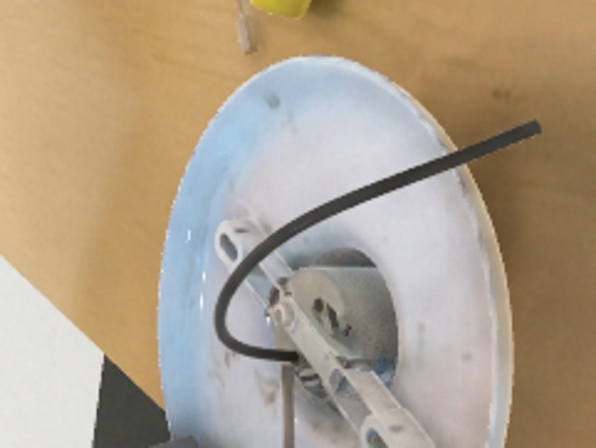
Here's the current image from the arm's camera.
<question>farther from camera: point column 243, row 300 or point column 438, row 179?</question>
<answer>point column 243, row 300</answer>
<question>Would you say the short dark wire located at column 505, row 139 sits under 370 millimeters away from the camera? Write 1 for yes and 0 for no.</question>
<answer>1</answer>
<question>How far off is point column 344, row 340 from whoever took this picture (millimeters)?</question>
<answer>approximately 254 millimeters</answer>
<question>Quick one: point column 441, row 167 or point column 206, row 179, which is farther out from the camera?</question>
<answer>point column 206, row 179</answer>
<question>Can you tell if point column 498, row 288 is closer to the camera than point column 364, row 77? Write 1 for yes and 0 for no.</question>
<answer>1</answer>
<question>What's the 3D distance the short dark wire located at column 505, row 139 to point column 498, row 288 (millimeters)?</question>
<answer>approximately 30 millimeters</answer>
